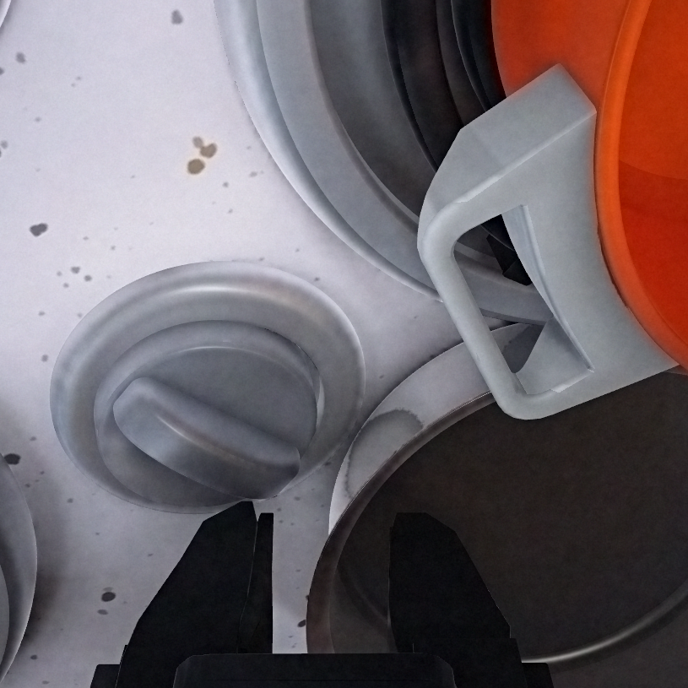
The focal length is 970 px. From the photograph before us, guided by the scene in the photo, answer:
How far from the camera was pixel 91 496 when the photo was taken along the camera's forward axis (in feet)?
0.592

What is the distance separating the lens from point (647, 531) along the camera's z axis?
0.658ft

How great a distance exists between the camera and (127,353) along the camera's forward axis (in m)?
0.155

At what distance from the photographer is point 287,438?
0.167m

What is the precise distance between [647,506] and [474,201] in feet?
0.425

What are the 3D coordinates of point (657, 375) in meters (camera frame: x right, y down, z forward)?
(0.059, 0.006, 0.184)

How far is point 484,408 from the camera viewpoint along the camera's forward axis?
183 millimetres

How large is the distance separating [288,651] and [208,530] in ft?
0.246

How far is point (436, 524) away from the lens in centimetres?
16.5

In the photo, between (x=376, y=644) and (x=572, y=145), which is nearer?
(x=572, y=145)

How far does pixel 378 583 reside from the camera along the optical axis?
200mm

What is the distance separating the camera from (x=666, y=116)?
0.432 feet

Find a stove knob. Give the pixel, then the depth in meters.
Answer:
(193,436), 0.151 meters

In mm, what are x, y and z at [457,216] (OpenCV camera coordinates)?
(10, -11, 87)

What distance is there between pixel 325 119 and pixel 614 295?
51 millimetres

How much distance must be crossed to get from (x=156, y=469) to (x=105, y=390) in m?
0.018

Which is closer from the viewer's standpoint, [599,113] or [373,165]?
[599,113]

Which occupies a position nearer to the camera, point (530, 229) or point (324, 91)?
point (530, 229)
